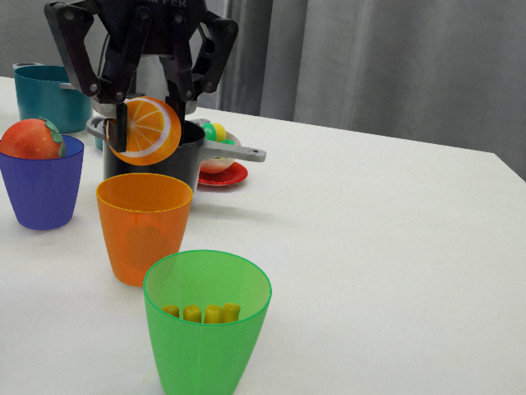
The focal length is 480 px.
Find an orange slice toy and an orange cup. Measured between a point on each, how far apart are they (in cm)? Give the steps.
Orange slice toy: pixel (157, 140), depth ≈ 36.1 cm
Orange cup: pixel (152, 209), depth ≈ 44.2 cm
Difference across the image ≈ 5.8 cm
Depth difference = 44.2 - 36.1 = 8.1 cm
Straight-line distance = √(difference across the image² + depth difference²) = √(5.8² + 8.1²) = 10.0 cm
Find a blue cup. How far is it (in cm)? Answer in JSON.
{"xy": [53, 201], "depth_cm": 45.6}
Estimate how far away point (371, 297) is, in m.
0.443
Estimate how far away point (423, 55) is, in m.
1.360
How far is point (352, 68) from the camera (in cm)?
142.3
